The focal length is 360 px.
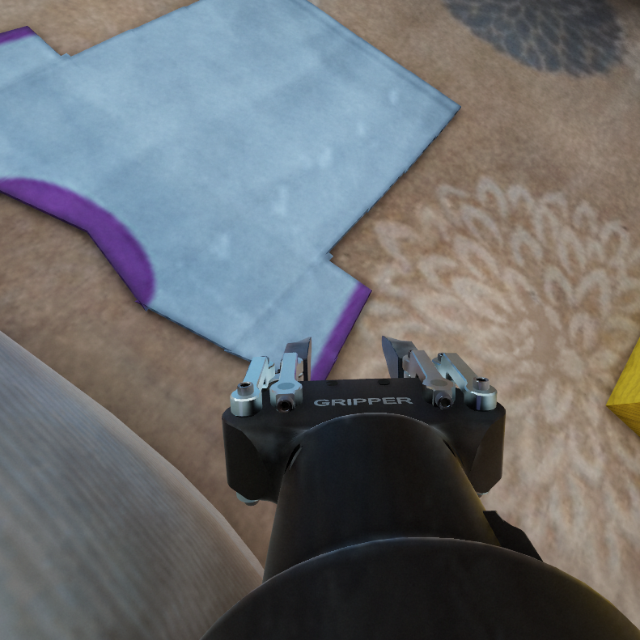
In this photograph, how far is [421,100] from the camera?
43.2cm

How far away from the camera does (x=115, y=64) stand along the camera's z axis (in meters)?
0.367

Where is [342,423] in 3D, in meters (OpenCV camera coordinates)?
(0.006, 0.025, 0.092)

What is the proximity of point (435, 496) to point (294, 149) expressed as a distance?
37.8 cm

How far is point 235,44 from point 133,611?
0.504 metres

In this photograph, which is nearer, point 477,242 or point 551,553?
point 551,553

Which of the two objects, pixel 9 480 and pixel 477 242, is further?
pixel 477 242

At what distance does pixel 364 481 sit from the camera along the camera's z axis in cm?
7.0

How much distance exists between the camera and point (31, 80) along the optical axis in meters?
0.344

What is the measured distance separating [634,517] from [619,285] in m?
0.239

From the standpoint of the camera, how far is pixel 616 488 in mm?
329

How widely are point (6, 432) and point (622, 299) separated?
20.65 inches

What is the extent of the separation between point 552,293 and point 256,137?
0.359 m

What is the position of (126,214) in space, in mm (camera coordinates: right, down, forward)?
(-169, -95, 321)

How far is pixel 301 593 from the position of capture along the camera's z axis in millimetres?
42

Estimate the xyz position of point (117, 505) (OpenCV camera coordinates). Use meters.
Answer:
(-0.064, 0.058, 0.124)

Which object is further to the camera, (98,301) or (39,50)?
(39,50)

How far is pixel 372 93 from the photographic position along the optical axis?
1.380 feet

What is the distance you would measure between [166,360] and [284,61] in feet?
1.199

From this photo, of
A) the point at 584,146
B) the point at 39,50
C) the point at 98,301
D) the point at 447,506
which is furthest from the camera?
the point at 584,146

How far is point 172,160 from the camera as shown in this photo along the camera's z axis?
345 millimetres

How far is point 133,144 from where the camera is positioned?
0.343 m

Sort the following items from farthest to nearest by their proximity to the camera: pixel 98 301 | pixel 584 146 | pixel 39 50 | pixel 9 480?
pixel 584 146
pixel 39 50
pixel 98 301
pixel 9 480
